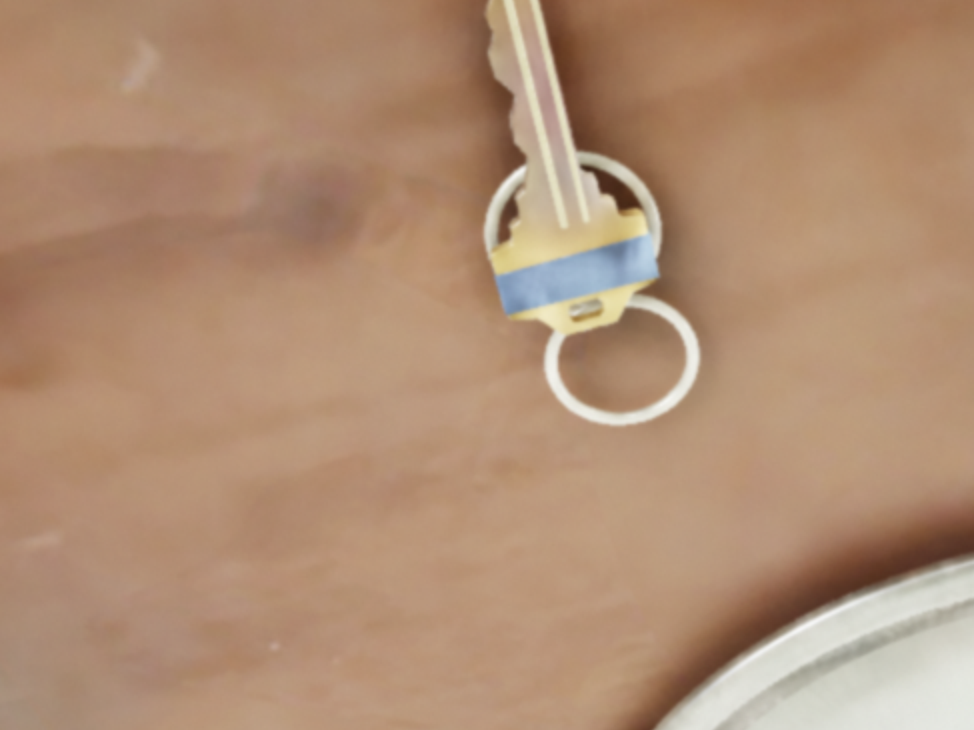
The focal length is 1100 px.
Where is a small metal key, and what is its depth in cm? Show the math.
Pixel: (561, 261)
Opposite edges: (484, 227), (640, 180)
Size in the image = √((640 − 484)² + (227 − 180)²) = 163 px
True size ≈ 2.3 cm
Depth = focal length × true size / size in the image = 1100 × 2.3 / 163 = 15.5 cm
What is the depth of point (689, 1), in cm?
14.4
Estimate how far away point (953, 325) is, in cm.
16.4
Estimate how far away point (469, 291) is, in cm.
16.4
